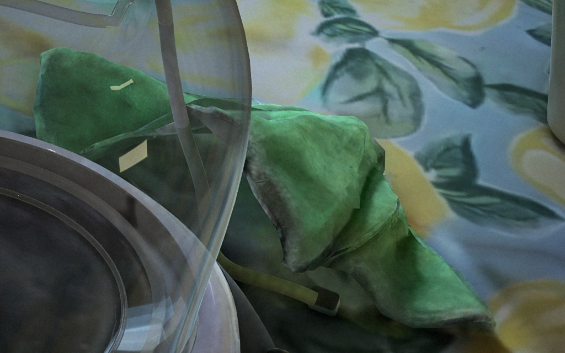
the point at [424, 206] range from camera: 73.6 cm
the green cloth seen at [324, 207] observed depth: 65.3 cm
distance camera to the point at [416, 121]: 77.9 cm
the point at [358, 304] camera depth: 68.6 cm
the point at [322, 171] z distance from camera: 66.6 cm
